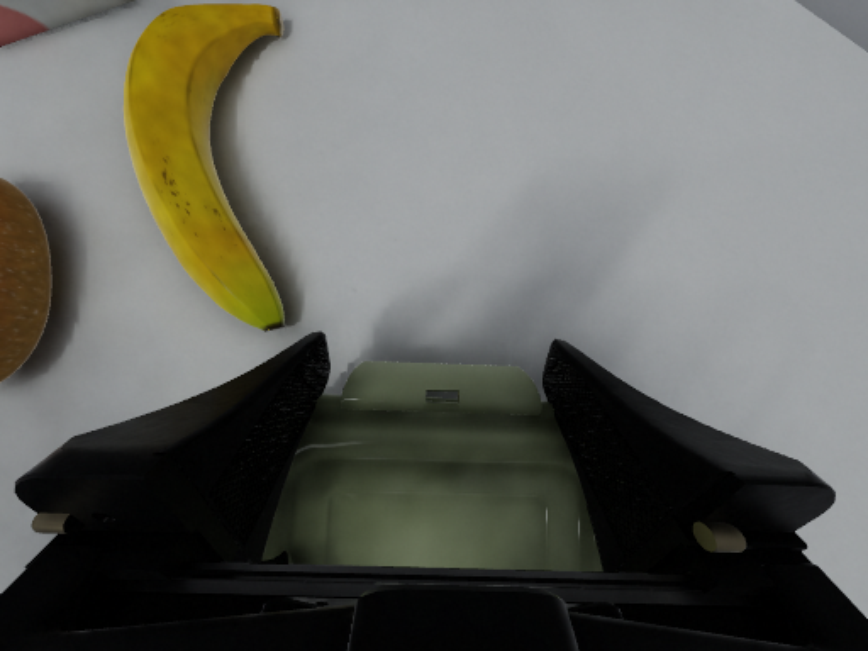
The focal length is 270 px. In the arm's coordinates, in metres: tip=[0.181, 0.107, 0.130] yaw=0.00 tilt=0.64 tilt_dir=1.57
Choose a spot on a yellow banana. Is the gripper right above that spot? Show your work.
Yellow banana: pixel (187, 75)
Spot straight below the gripper: (435, 353)
Error right in the picture ≈ -0.140 m
Error up in the picture ≈ 0.143 m
Picture right, in the arm's axes = (cos(yaw), sin(yaw)) = (cos(0.00), sin(0.00)) = (1.000, 0.000)
Picture up, in the arm's axes = (-sin(yaw), cos(yaw)) = (0.000, 1.000)
Move = error right × picture right + error up × picture up = -0.140 × (1.000, 0.000) + 0.143 × (0.000, 1.000) = (-0.140, 0.143) m
New position = tip + move = (0.181, 0.107) + (-0.140, 0.143) = (0.041, 0.250) m
Length of the move = √((-0.140)² + 0.143²) = 0.200 m
Lined up (within 0.02 m)? 0.200 ≥ 0.02, so no
